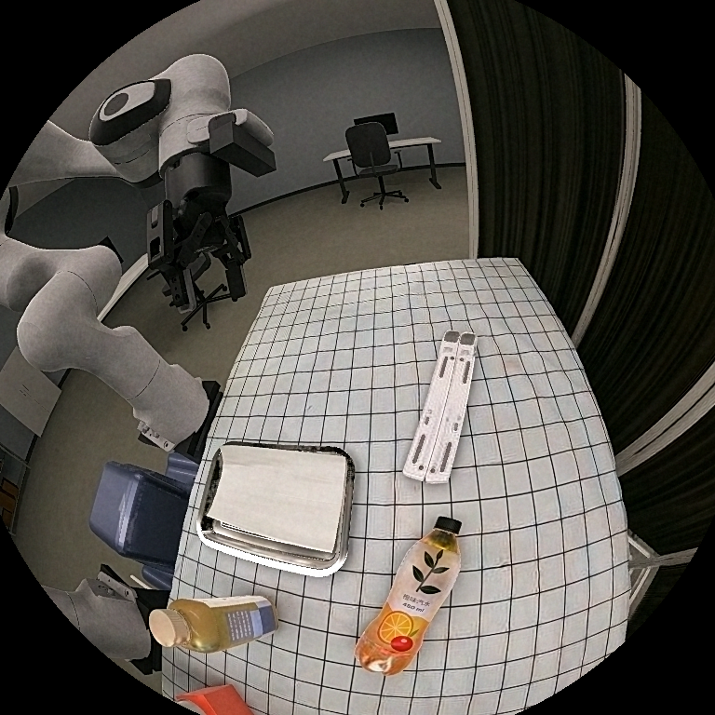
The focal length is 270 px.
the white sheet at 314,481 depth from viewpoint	351 mm
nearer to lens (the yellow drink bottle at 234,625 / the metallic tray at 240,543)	the yellow drink bottle
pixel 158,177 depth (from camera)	247 mm
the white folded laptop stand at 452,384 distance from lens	396 mm
